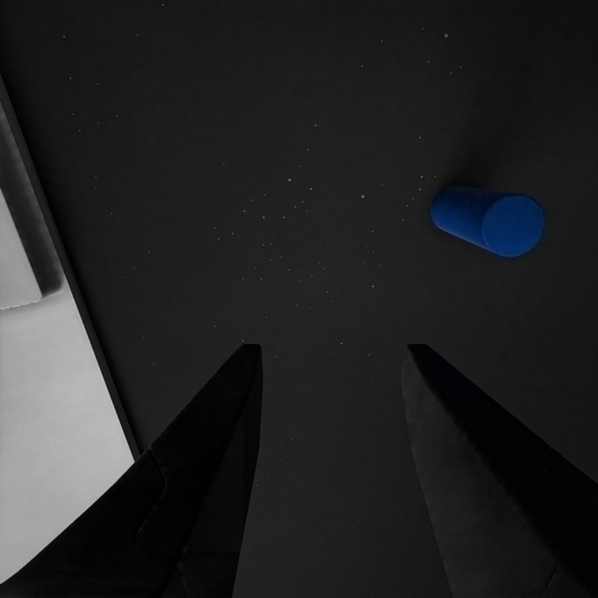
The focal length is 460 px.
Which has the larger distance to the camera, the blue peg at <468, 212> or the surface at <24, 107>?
surface at <24, 107>
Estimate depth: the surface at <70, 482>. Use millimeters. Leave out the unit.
190
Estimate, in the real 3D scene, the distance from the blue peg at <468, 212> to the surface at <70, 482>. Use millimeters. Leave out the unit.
182
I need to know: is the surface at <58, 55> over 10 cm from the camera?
Yes.
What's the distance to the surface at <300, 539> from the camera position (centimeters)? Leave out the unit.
20.5
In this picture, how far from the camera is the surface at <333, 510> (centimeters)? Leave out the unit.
20.1
